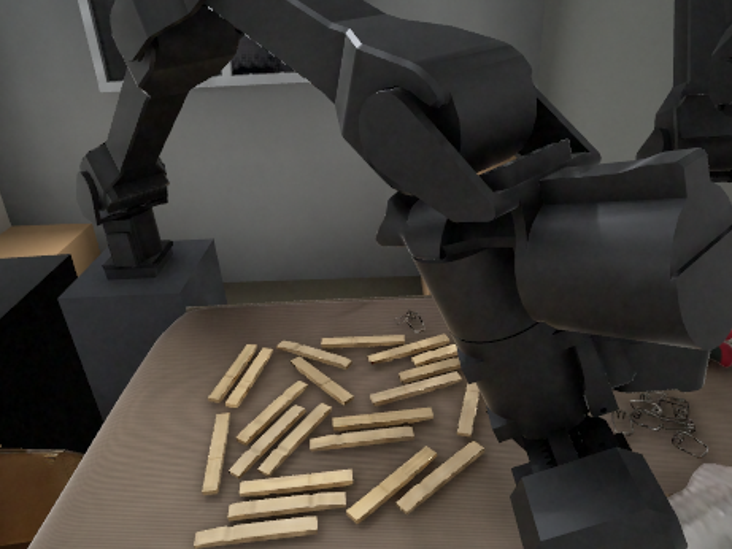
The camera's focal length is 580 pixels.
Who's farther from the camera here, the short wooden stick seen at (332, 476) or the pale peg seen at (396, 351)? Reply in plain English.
From the camera's viewpoint, the farther of the short wooden stick seen at (332, 476) and the pale peg seen at (396, 351) is the pale peg.
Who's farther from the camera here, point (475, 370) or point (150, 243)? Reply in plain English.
From the camera's viewpoint, the farther of point (475, 370) and point (150, 243) is point (150, 243).
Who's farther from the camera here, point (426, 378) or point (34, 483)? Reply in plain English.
From the camera's viewpoint, the farther of point (426, 378) and point (34, 483) is point (34, 483).
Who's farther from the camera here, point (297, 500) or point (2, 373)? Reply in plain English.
From the camera's viewpoint, the farther of point (297, 500) and point (2, 373) is point (2, 373).
